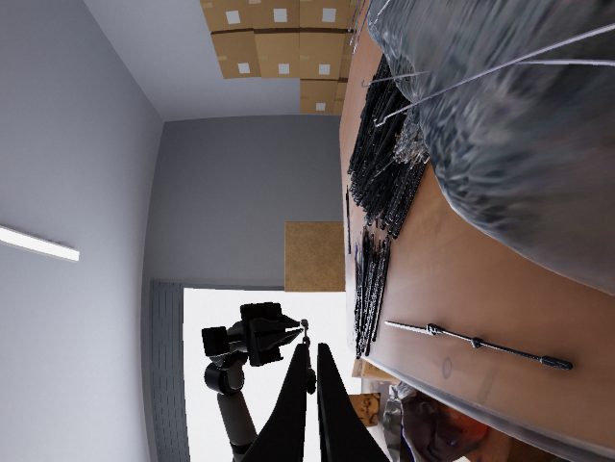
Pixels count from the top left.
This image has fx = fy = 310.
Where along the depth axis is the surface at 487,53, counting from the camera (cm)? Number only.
6.2

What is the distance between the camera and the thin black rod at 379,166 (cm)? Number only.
34.3

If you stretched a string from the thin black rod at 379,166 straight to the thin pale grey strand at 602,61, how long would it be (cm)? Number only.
31.7

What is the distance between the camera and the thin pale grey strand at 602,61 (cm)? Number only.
3.1

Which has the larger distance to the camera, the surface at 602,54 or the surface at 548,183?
surface at 548,183

